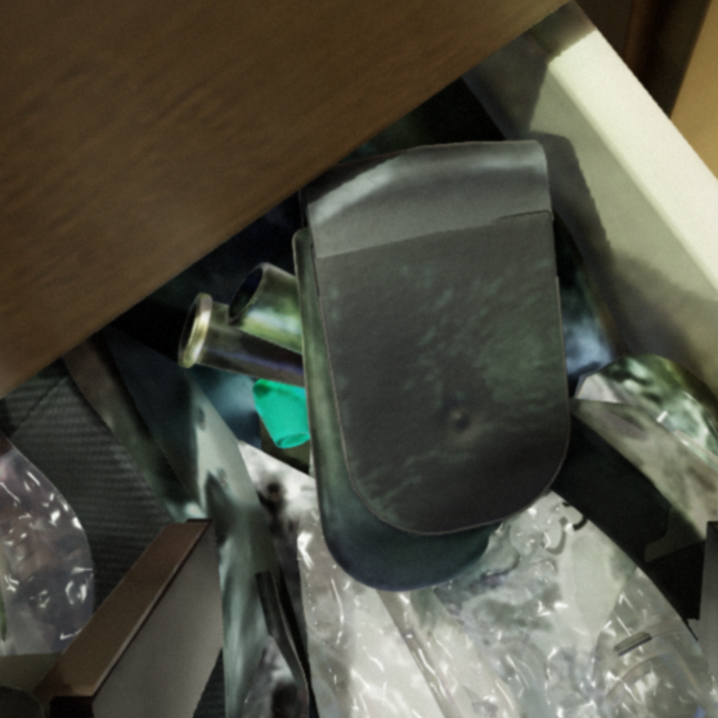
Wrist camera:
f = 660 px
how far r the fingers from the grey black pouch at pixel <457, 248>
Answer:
about 60 mm
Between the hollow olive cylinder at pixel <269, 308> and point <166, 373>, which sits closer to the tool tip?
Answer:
the hollow olive cylinder at pixel <269, 308>
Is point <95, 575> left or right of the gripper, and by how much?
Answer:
77 mm to the left
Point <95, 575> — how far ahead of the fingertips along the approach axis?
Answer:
about 36 mm
